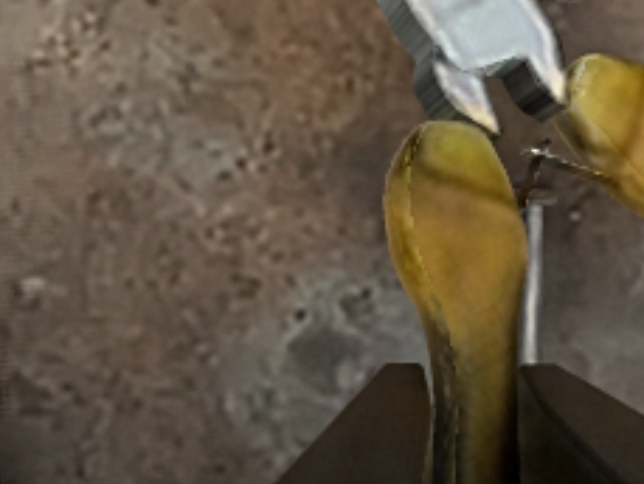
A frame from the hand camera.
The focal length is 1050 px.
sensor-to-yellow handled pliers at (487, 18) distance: 0.109 m.
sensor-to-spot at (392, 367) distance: 0.106 m.
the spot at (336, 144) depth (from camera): 0.151 m.
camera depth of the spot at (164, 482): 0.159 m.
